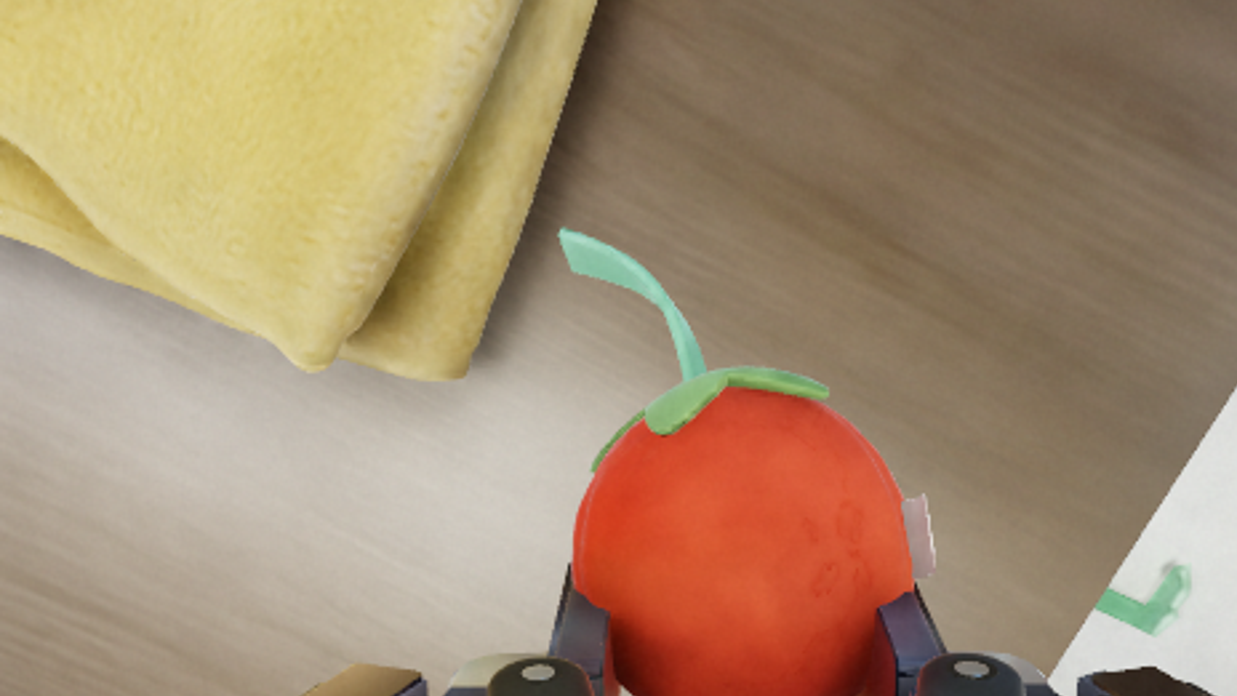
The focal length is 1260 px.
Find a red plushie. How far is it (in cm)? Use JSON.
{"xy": [723, 593], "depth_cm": 16.3}
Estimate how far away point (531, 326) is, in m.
0.271
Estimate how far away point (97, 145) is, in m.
0.237
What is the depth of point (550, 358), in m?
0.273
